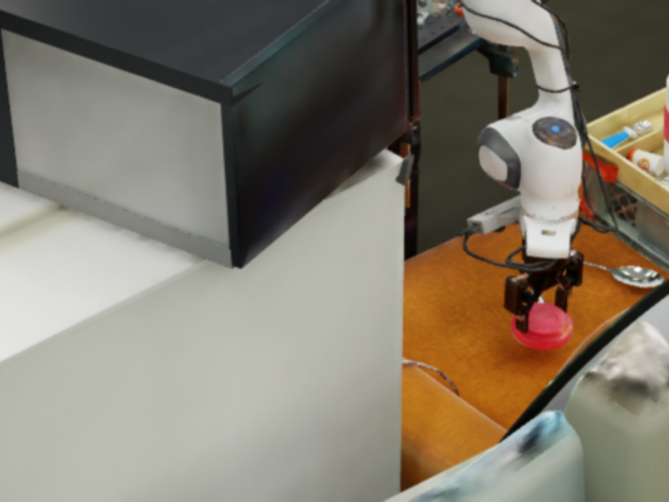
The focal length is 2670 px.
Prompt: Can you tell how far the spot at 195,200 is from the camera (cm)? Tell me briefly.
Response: About 321 centimeters from the camera.

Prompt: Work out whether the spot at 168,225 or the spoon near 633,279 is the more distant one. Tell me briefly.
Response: The spoon near 633,279.

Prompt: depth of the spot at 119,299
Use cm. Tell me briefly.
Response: Looks like 321 centimeters.

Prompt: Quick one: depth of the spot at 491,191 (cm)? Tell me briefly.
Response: Maybe 537 centimeters.

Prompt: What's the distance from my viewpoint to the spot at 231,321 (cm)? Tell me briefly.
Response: 336 centimeters from the camera.

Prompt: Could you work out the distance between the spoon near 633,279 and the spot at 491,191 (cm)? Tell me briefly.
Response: Looks like 105 centimeters.

